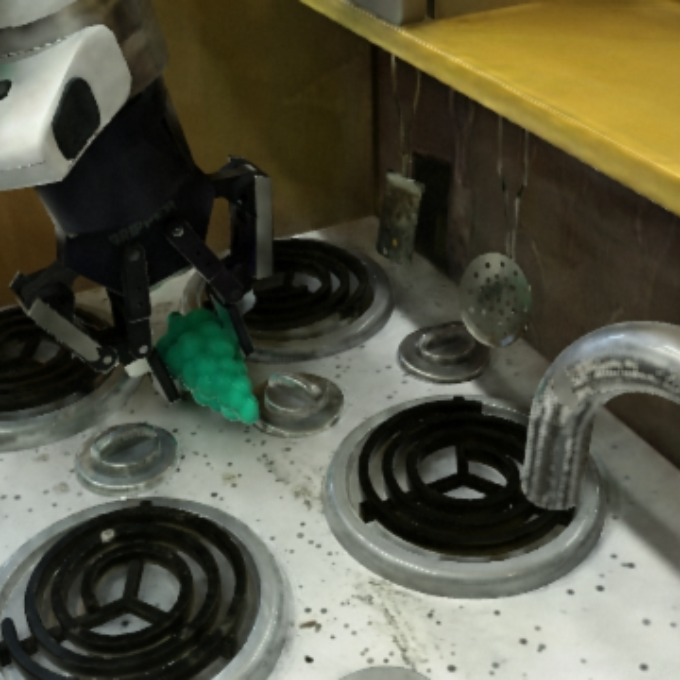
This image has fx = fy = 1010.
width of the hob knob located at <310, 399>? In m, please. Roughly is fine. Answer: About 0.03 metres, judging by the image.
What depth does the camera see the hob knob located at <310, 399> at? In m, please. Roughly is fine. Answer: It's 0.53 metres away.
please estimate depth for the green grapes
In m, please. Roughly is fine. Answer: It's about 0.53 metres away.
